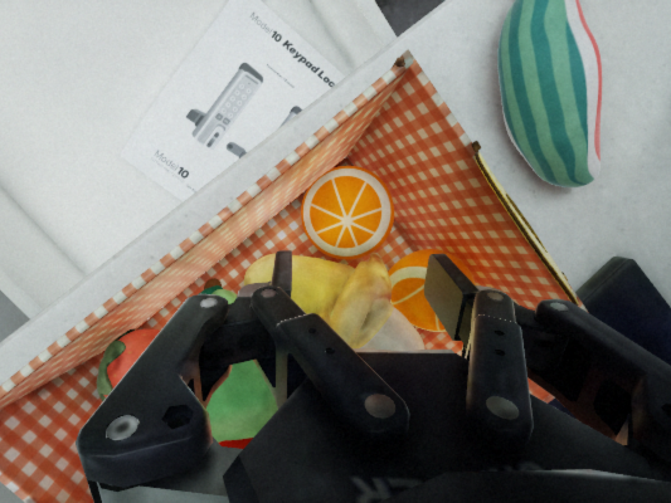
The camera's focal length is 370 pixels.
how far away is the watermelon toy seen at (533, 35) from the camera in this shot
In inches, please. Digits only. 8.8
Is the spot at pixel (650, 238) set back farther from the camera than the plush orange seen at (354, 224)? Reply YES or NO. YES
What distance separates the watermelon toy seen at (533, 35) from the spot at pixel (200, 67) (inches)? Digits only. 11.6
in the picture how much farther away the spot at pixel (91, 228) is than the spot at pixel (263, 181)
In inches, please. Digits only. 9.0
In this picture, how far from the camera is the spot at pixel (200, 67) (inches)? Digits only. 14.5
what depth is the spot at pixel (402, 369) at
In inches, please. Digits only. 3.8
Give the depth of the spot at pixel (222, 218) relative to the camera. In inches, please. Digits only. 6.1
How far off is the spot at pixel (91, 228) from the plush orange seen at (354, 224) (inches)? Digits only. 12.7
